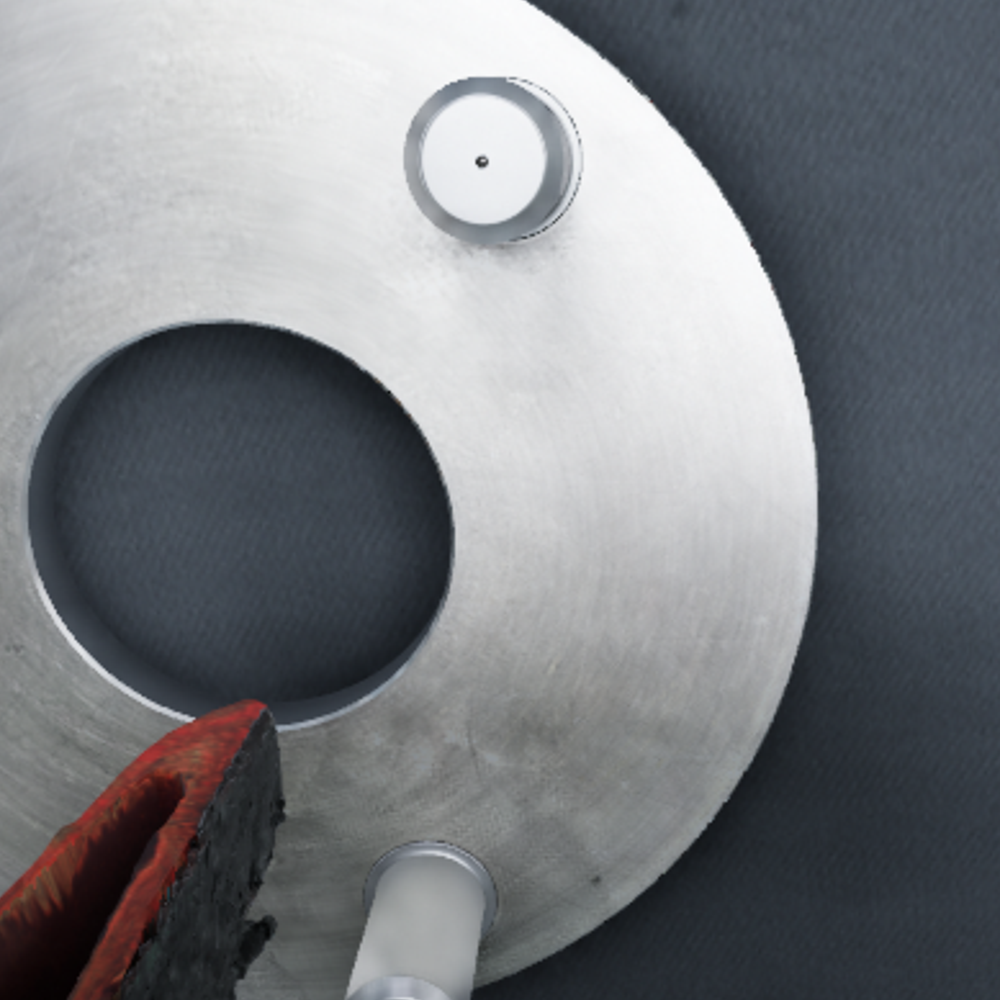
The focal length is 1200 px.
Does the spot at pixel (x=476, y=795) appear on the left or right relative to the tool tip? Left, judging by the image.
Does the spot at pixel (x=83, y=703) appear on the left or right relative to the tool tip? Left, judging by the image.
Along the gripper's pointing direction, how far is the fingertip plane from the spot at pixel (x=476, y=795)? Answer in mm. 41 mm forward.
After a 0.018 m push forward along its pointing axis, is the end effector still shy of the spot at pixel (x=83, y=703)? yes
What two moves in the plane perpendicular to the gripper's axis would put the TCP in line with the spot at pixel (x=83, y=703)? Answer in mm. It's 69 mm left and 20 mm down in the gripper's frame.
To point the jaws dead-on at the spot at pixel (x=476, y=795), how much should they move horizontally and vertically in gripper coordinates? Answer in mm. The in-plane displacement from the gripper axis to the spot at pixel (x=476, y=795) amounts to 21 mm left and 32 mm down.
